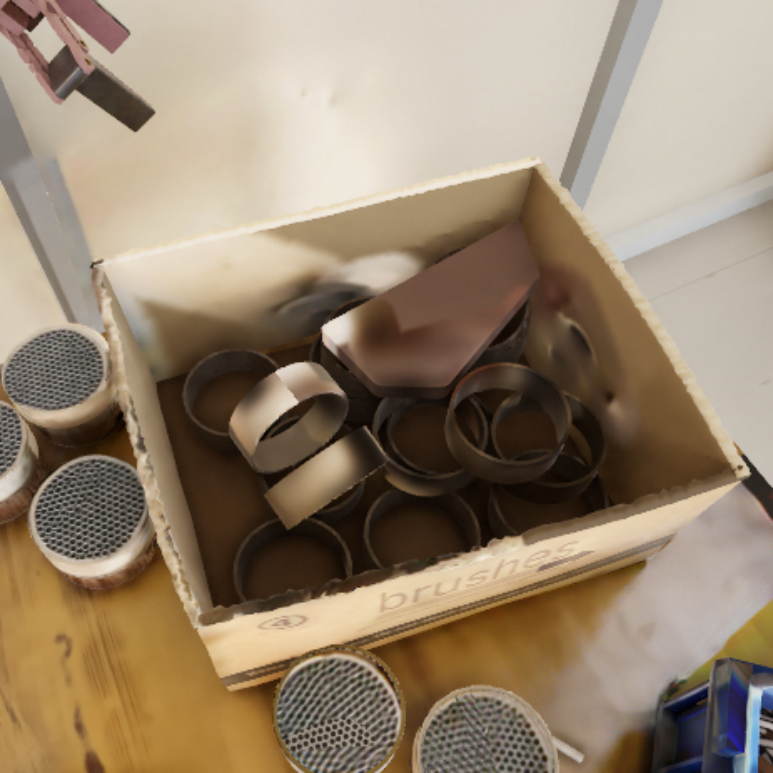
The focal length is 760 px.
Estimate the pinkish-brown slab's real width, not how big it looks in the image.
(a) 8.2 cm
(b) 4.4 cm
=> a
How much does the pinkish-brown slab measure along its longest side?
(a) 10.0 cm
(b) 15.7 cm
(c) 6.4 cm
=> b
the depth at the pinkish-brown slab?
(a) 55.6 cm
(b) 195.3 cm
(c) 84.5 cm
(d) 128.5 cm
=> a
